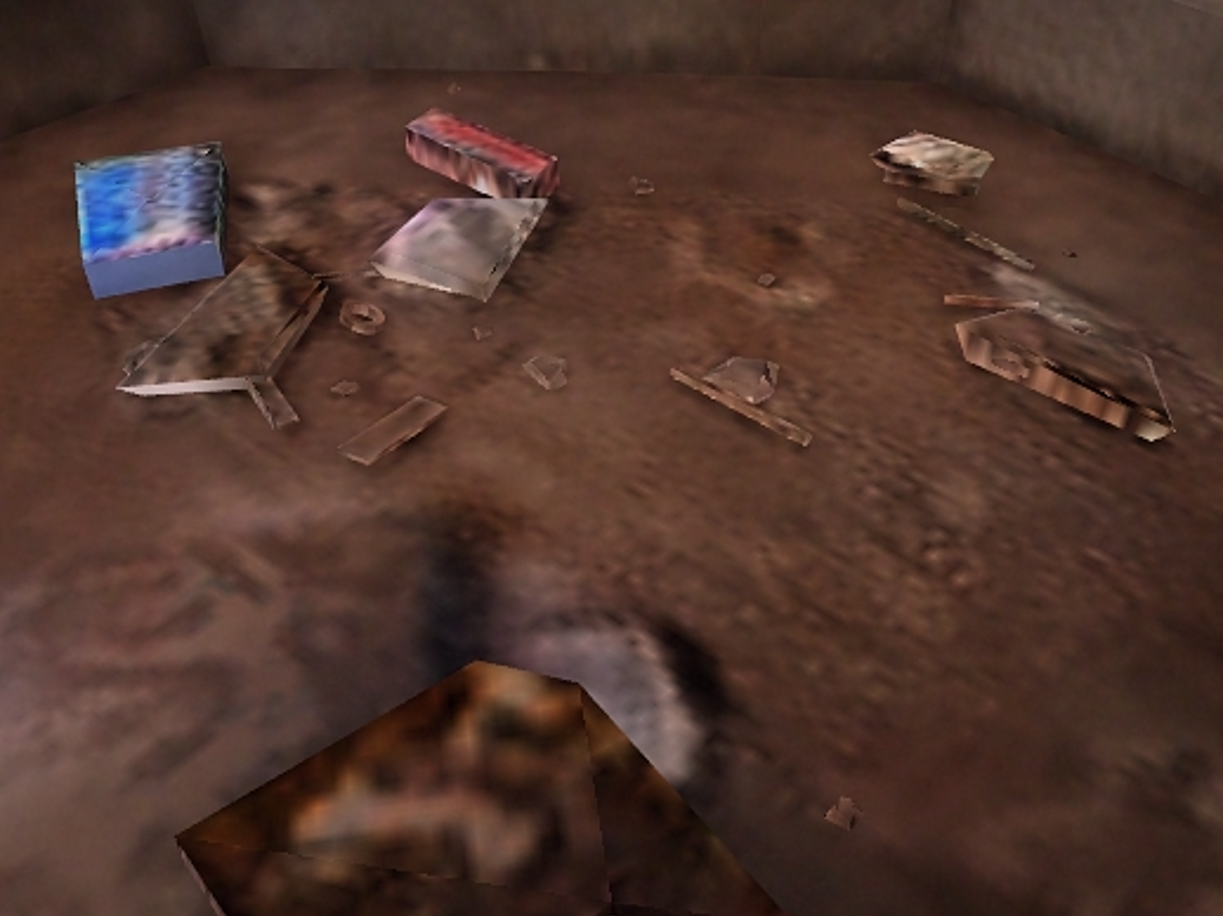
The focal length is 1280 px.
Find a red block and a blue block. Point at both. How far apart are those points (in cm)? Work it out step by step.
Red block: pixel (525, 164), depth ≈ 23.6 cm
Blue block: pixel (135, 239), depth ≈ 21.6 cm
Gap across the image ≈ 6.6 cm
Depth gap = 23.6 - 21.6 = 2.0 cm
Distance = √(gap across the image² + depth gap²) = √(6.6² + 2.0²) = 6.9 cm
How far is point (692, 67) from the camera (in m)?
0.282
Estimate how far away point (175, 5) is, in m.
0.268
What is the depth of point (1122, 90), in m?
0.255
